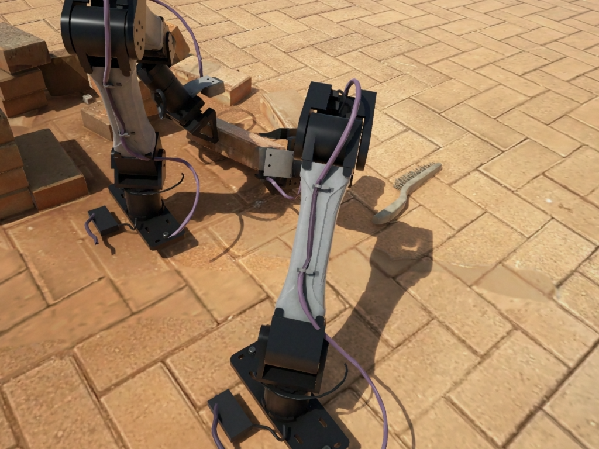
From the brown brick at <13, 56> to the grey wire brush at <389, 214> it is 88.4cm.
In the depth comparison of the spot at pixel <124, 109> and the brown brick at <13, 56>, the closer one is the spot at pixel <124, 109>.
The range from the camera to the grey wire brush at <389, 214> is 101.3cm.
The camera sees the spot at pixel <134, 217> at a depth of 91.5cm.
